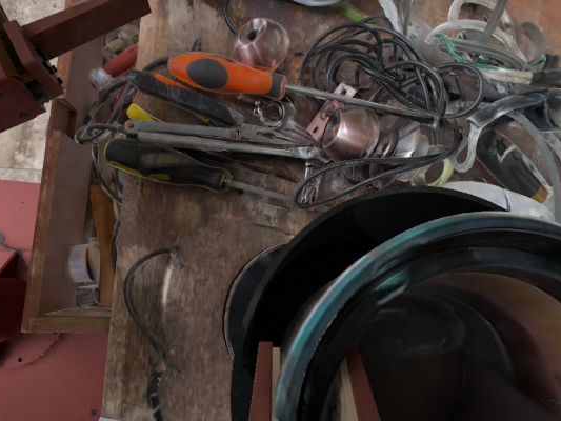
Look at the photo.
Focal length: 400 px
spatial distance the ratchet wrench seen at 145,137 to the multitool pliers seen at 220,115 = 7 centimetres
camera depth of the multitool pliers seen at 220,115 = 37 centimetres
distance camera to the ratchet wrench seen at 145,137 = 35 centimetres
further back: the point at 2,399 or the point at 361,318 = the point at 2,399
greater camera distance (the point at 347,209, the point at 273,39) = the point at 273,39
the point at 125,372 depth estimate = 36 centimetres
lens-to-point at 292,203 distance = 40 centimetres
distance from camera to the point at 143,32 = 41 centimetres
